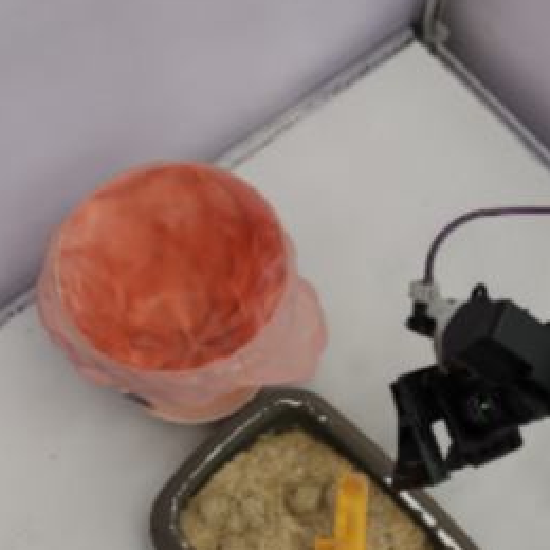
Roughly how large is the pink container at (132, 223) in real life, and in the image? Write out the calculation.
Actual size ~ 26.7 cm
Opposite edges: (40, 318), (295, 254)
Size in the image = sqrt((295 - 40)**2 + (318 - 254)**2) = 263 px
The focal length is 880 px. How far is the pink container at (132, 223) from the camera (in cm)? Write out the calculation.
Depth = focal length * actual size / size in the image = 880 * 26.7 / 263 = 89.3 cm
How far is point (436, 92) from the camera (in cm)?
124.8
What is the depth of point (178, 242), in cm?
104.7
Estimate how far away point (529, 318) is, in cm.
68.3
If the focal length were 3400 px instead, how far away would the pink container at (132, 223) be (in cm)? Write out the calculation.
Depth = focal length * actual size / size in the image = 3400 * 26.7 / 263 = 345.2 cm
